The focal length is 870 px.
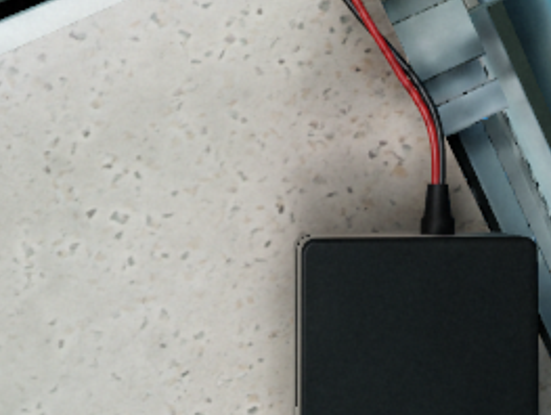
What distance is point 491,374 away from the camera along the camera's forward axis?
227 mm

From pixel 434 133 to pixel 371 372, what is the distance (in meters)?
0.068

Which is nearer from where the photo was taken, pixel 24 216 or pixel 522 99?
pixel 24 216

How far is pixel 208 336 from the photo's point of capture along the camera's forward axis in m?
0.251

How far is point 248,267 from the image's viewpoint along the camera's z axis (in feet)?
0.826

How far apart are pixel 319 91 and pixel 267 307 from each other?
6.4 cm

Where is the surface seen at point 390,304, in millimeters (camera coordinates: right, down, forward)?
(30, 25, 225)

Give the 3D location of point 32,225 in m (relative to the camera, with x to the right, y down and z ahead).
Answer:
(-0.066, 0.005, 0.248)

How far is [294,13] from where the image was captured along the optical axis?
0.823ft

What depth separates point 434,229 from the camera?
23.8 cm

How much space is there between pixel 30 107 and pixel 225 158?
0.055 meters

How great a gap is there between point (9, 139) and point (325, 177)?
0.088 metres

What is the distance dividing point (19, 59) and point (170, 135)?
0.046m

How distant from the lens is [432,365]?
0.226 meters

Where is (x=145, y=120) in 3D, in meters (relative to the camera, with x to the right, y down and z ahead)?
(-0.036, -0.025, 0.249)

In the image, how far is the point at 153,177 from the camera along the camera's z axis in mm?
250

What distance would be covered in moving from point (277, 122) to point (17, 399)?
103 millimetres

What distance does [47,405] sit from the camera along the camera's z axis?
249 millimetres

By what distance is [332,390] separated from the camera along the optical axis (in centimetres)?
22.5
